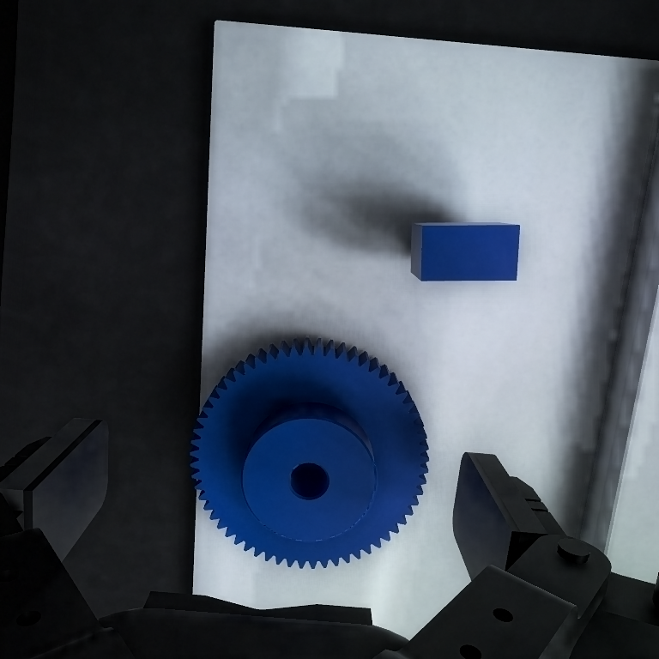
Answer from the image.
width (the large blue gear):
6 cm
